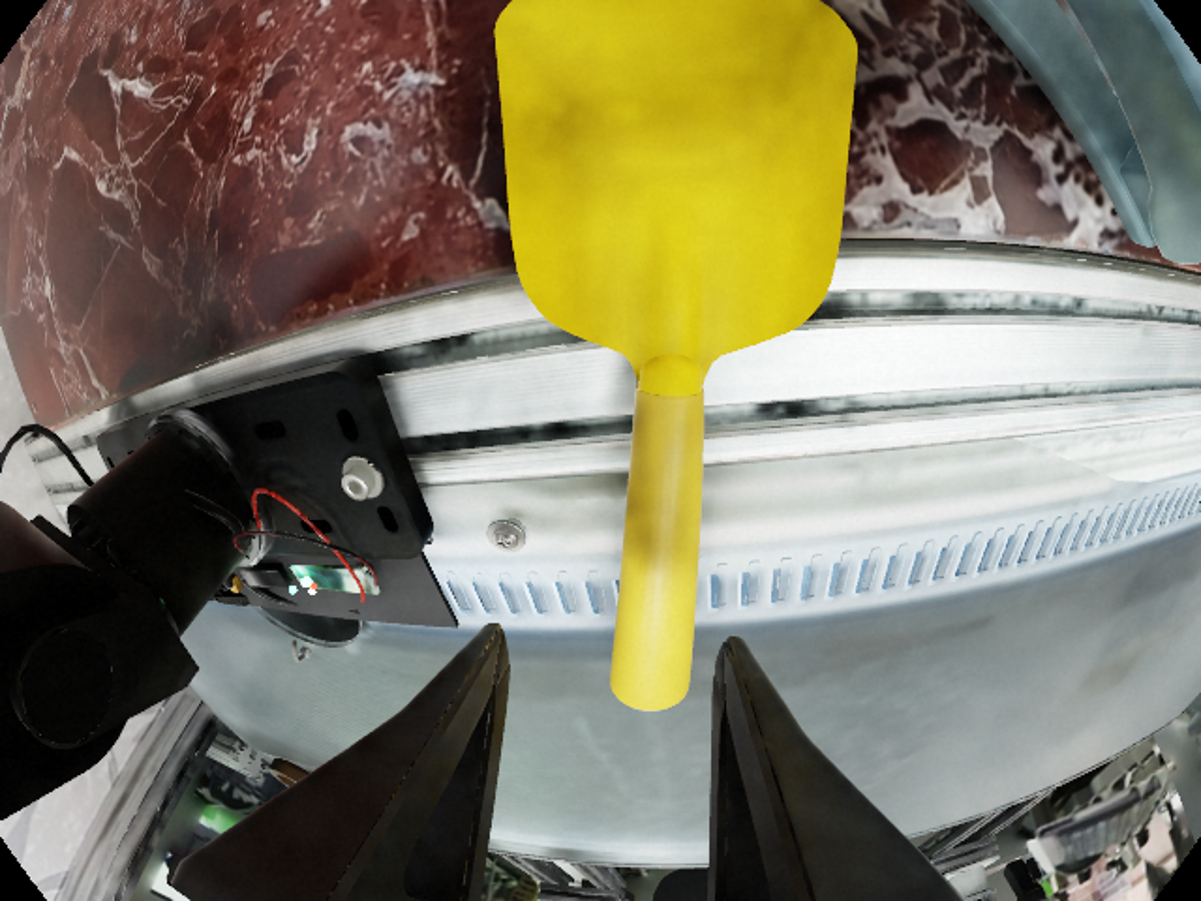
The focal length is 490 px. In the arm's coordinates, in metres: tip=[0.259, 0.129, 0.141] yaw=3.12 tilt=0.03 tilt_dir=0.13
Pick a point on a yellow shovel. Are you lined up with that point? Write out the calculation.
Yellow shovel: at (640, 192)
Going straight down, the gripper lands at: (624, 530)
Gap right in the picture: about 0.001 m
Gap up in the picture: about 0.087 m
Picture right, in the arm's axes = (cos(yaw), sin(yaw)) = (cos(3.12), sin(3.12)) = (-1.000, 0.022)
Picture up, in the arm's axes = (-sin(yaw), cos(yaw)) = (-0.022, -1.000)
Move = gap right * picture right + gap up * picture up = 0.001 * (-1.000, 0.022) + 0.087 * (-0.022, -1.000) = (-0.003, -0.087) m
Target = tip + move = (0.259, 0.129) + (-0.003, -0.087) = (0.256, 0.042) m
Distance to move = sqrt((-0.003)^2 + (-0.087)^2) = 0.087 m
Lined up (within 0.02 m)? 0.087 >= 0.02, so no
